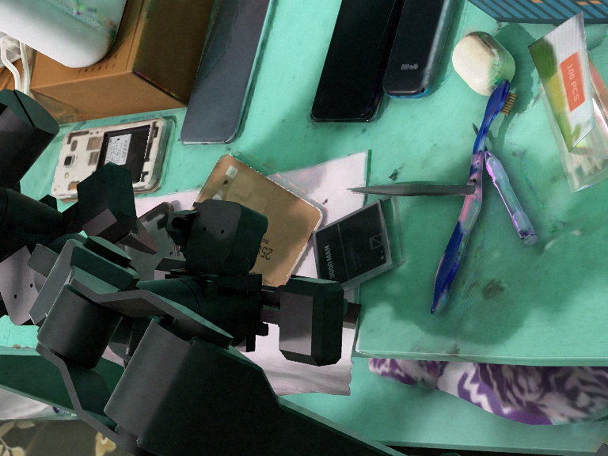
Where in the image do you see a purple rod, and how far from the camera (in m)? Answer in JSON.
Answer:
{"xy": [503, 186], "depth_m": 1.365}

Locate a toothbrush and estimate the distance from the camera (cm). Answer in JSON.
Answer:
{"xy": [503, 96], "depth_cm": 139.0}

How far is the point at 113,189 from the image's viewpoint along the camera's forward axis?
1.464 m

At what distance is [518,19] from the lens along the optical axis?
141.7 cm

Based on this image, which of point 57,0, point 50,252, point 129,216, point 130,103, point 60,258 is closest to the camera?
point 60,258

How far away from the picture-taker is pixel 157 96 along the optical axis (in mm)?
1656

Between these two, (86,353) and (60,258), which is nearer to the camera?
(86,353)

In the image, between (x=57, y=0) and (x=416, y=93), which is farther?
(x=57, y=0)

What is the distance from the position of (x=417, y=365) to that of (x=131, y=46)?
0.450 meters

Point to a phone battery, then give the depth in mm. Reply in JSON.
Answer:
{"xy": [342, 240], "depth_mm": 1460}

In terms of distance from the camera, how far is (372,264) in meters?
1.431

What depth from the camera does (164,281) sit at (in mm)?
1293

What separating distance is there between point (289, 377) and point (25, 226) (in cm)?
26.5

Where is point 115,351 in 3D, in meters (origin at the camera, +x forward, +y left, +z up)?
(1.275, 0.136, -0.089)

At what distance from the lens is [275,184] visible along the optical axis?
1542 mm

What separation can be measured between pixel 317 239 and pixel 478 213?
6.33 inches

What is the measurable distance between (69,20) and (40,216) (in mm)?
210

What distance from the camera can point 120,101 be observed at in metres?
1.688

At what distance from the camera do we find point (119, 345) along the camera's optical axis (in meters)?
1.264

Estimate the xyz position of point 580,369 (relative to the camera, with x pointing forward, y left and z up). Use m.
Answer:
(1.630, -0.256, -0.131)
